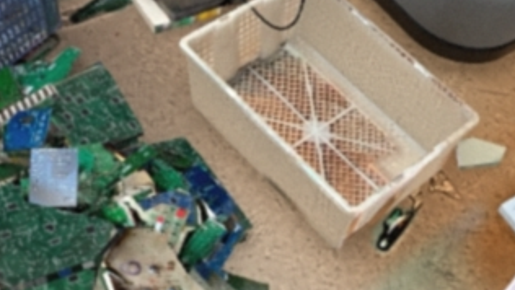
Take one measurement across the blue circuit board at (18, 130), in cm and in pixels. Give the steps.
Actual size ≈ 7.7 cm
Opposite edges: (1, 132), (48, 128)
Size in the image = √((48 − 1)² + (132 − 128)²) = 47 px
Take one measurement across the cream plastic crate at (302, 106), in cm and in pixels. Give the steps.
Actual size ≈ 48.9 cm
Opposite edges: (234, 9), (415, 190)
Size in the image = √((415 − 234)² + (190 − 9)²) = 256 px
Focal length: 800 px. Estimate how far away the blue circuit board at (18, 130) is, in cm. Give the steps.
Distance from the camera = focal length × actual size ÷ size in the image = 800 × 7.7 ÷ 47 = 131.1 cm
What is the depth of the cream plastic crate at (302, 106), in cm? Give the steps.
Distance from the camera = focal length × actual size ÷ size in the image = 800 × 48.9 ÷ 256 = 152.8 cm
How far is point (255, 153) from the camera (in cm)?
151.2
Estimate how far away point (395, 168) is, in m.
1.59
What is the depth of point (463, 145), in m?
1.66
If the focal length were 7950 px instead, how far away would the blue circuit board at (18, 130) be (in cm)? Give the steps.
Distance from the camera = focal length × actual size ÷ size in the image = 7950 × 7.7 ÷ 47 = 1302.4 cm
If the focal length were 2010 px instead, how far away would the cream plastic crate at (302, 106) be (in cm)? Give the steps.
Distance from the camera = focal length × actual size ÷ size in the image = 2010 × 48.9 ÷ 256 = 383.9 cm
